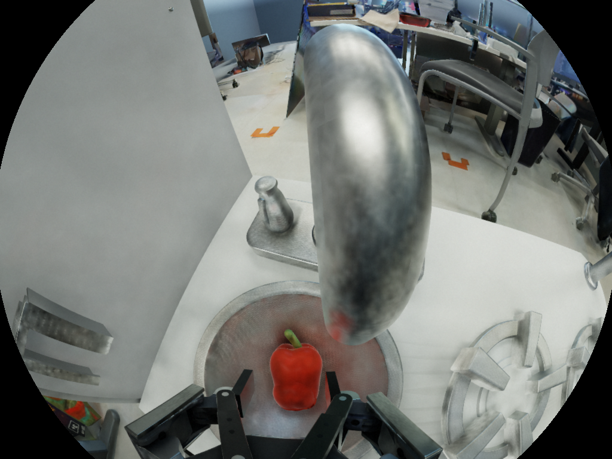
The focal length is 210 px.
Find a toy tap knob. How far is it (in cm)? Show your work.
Position in the image: (274, 207)
Endpoints: (259, 211), (285, 198)
Size in the image = sqrt((285 - 259)^2 + (211 - 198)^2) = 29 px
True size ≈ 2.3 cm
Depth = focal length * true size / size in the image = 210 * 2.3 / 29 = 16.7 cm
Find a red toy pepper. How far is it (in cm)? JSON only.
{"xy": [290, 383], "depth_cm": 14.3}
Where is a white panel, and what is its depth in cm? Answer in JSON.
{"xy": [138, 400], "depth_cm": 11.5}
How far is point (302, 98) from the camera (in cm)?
138.7
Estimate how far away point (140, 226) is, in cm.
12.5
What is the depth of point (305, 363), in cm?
15.0
